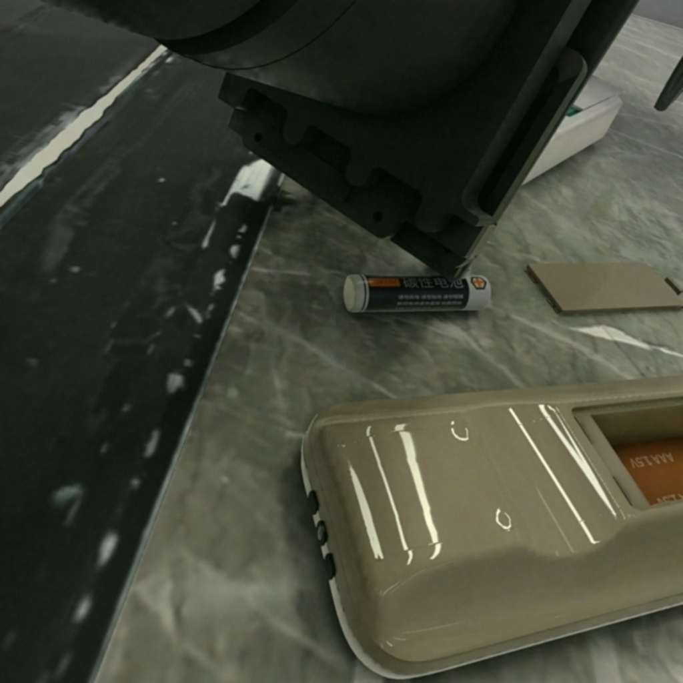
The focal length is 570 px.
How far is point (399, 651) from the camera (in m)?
0.09
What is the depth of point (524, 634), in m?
0.09
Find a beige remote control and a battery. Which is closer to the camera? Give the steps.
Beige remote control: pixel (466, 507), depth ≈ 9.7 cm
Battery: pixel (376, 293), depth ≈ 15.4 cm
Depths: 9.7 < 15.4
Closer to the camera: beige remote control
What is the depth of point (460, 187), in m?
0.12
